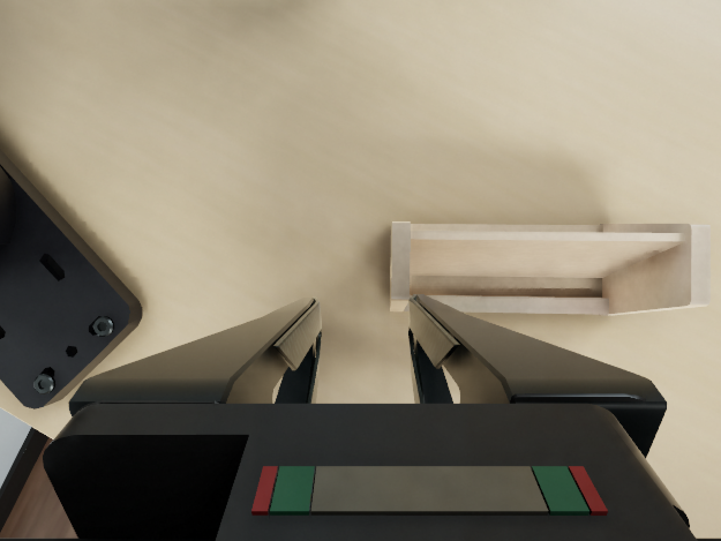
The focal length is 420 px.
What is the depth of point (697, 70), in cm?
19.5
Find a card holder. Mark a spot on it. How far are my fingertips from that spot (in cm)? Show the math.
Where the fingertips would meet: at (366, 319), depth ≈ 13.3 cm
Card holder: at (570, 261), depth ≈ 16.7 cm
Forward = object depth - fingertip depth = 16.7 - 13.3 = 3.4 cm
Right of the fingertips ≈ 8.2 cm
Down from the fingertips ≈ -2.0 cm
Total distance = sqrt(forward^2 + right^2 + down^2) = sqrt(3.4^2 + 8.2^2 + (-2.0)^2) = 9.1 cm
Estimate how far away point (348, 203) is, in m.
0.203
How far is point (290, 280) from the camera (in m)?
0.204
